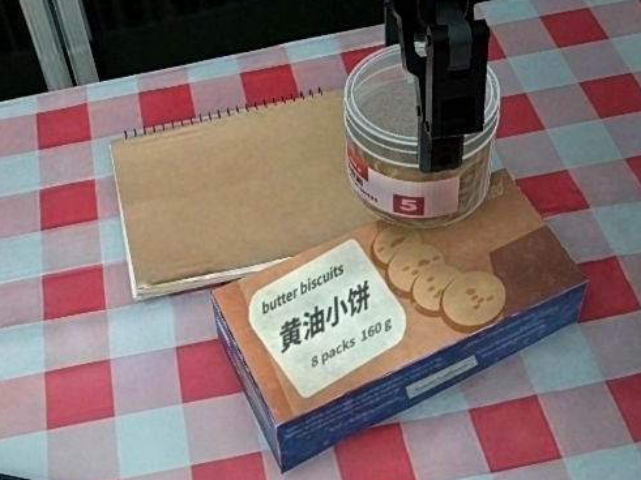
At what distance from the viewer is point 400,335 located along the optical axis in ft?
1.88

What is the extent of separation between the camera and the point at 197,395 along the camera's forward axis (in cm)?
61.0

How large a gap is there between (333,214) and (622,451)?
23.2 centimetres

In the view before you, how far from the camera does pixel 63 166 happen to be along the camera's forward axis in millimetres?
742

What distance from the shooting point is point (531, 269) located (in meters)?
0.60

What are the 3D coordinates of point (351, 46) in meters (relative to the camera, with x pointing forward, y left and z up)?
(0.812, -0.025, 0.156)

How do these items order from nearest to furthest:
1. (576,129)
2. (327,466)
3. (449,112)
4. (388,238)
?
(449,112) → (327,466) → (388,238) → (576,129)

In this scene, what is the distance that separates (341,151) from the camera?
72.0 cm

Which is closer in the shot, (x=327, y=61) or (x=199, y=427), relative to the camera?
(x=199, y=427)

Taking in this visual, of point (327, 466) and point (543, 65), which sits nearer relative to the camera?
point (327, 466)

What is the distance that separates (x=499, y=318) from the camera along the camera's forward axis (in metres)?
0.58

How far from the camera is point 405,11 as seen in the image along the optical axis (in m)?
0.47

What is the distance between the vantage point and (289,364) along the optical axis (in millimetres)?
563

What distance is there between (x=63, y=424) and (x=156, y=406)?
5.6 cm

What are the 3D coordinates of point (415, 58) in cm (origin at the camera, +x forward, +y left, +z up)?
(47.6, -4.4, 8.5)

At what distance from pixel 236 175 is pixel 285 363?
0.618ft

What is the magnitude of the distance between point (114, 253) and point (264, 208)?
0.11m

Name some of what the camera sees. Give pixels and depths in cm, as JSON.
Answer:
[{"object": "clear plastic jar", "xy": [445, 198], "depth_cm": 55.0}]
